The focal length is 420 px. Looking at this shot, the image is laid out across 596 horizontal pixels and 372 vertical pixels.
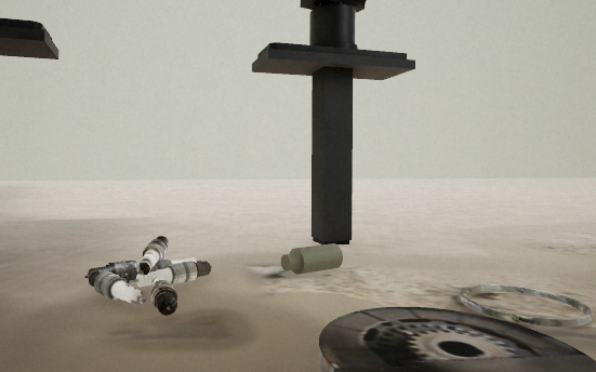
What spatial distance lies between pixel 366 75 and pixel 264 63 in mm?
166

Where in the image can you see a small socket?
(314,257)

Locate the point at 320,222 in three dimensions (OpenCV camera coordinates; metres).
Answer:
(0.030, 0.048, 0.576)

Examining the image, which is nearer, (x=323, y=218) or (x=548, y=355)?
(x=548, y=355)

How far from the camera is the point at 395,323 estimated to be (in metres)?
0.226

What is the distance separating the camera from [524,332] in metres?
0.221

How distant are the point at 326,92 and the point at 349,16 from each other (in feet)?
0.345

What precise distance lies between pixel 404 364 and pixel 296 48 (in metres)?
0.429

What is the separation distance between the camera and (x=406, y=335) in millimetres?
211

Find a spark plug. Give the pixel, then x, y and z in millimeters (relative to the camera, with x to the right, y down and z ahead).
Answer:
[155, 248], at (-125, 54, 356)

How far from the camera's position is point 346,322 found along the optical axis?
0.225 metres

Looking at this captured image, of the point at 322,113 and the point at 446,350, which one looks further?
the point at 322,113

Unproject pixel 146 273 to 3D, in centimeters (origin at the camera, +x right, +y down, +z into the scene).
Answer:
(-12.3, 7.0, 32.9)

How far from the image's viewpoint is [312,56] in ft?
1.733

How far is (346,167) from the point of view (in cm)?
57.5

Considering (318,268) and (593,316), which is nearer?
(593,316)

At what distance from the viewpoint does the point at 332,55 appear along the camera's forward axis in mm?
539

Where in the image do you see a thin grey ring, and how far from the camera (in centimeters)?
[555, 322], 29.6 centimeters

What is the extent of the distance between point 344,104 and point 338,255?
0.751 feet

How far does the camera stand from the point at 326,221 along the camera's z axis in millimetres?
568
